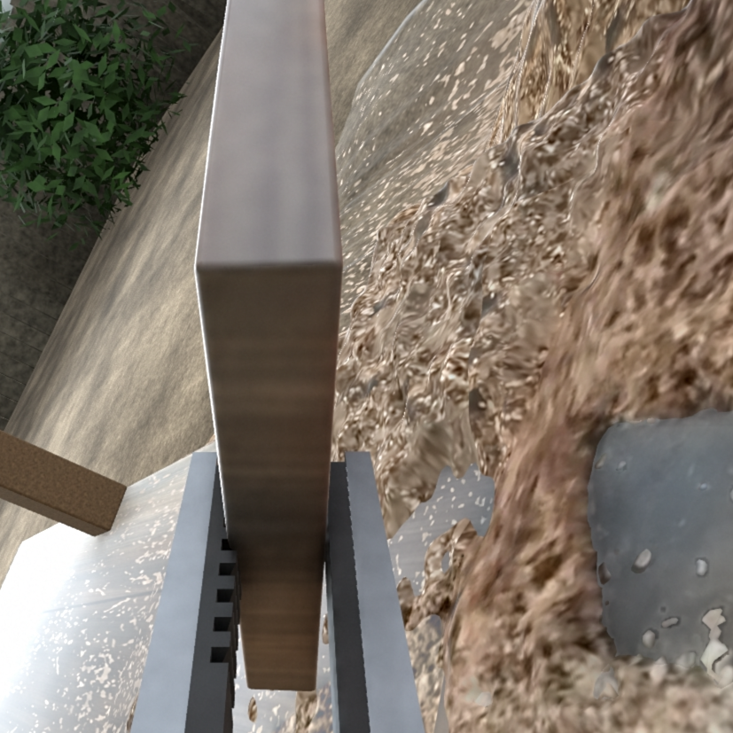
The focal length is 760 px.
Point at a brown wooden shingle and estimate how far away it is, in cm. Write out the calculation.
Position in the image: (270, 238)
Opposite edges: (200, 317), (340, 317)
Size in pixels = 340 − 200 = 140 px
Physical size ≈ 1.2 cm
Depth = focal length × physical size / size in pixels = 760 × 1.2 / 140 = 6.5 cm
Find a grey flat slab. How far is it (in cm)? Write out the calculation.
Position in the image: (666, 453)
Opposite edges: (665, 419), (665, 656)
Size in pixels = 656 − 419 = 237 px
Physical size ≈ 9.7 cm
Depth = focal length × physical size / size in pixels = 760 × 9.7 / 237 = 31.1 cm
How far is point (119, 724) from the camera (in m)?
0.71
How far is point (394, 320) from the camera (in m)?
0.52
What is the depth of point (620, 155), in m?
0.38
